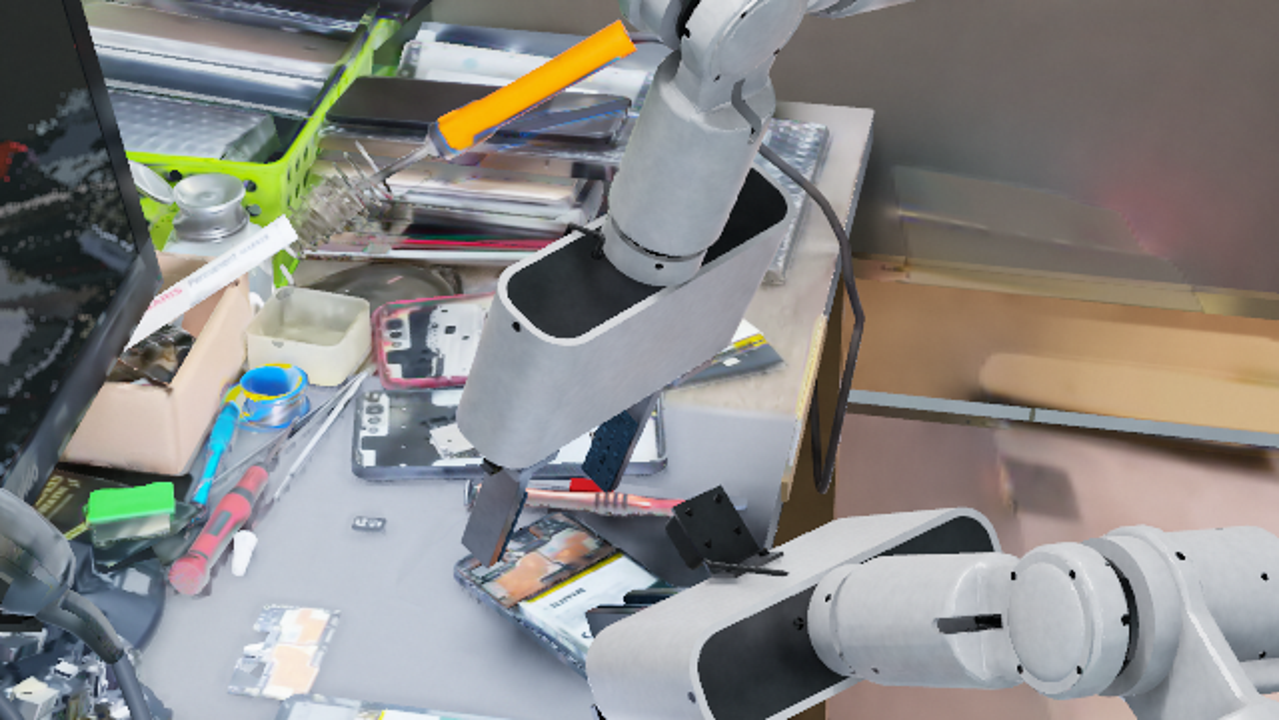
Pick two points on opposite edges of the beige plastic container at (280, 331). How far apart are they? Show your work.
Physical size: about 6.3 cm
Edge pixels: (249, 324), (367, 347)
Size in the image = sqrt((367 - 249)^2 + (347 - 324)^2) = 120 px
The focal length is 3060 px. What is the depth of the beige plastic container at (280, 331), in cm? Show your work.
Distance from the camera = focal length * physical size / size in the image = 3060 * 6.3 / 120 = 160.7 cm
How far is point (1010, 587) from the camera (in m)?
1.150
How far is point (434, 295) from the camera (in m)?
1.673
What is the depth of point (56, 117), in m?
1.452
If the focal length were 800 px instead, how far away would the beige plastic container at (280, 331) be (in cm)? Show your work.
Distance from the camera = focal length * physical size / size in the image = 800 * 6.3 / 120 = 42.0 cm
